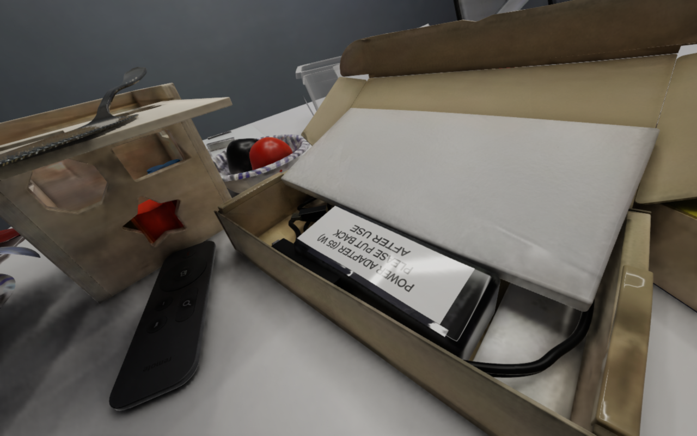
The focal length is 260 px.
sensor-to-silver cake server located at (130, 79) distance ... 0.217 m
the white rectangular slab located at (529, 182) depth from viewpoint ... 0.149 m
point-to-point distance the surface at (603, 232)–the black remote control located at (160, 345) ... 0.255 m
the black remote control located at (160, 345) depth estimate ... 0.169 m
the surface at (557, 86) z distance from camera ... 0.192 m
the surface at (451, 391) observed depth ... 0.109 m
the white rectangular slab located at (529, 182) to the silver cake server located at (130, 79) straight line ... 0.307 m
